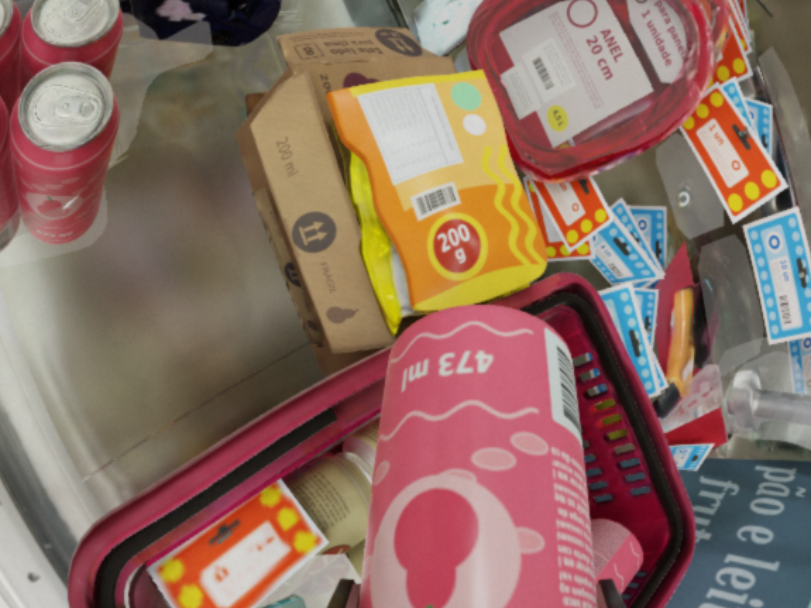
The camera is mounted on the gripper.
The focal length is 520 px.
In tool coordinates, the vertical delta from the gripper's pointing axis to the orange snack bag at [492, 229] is 103 mm up.
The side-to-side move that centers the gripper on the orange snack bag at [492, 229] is 10 mm right.
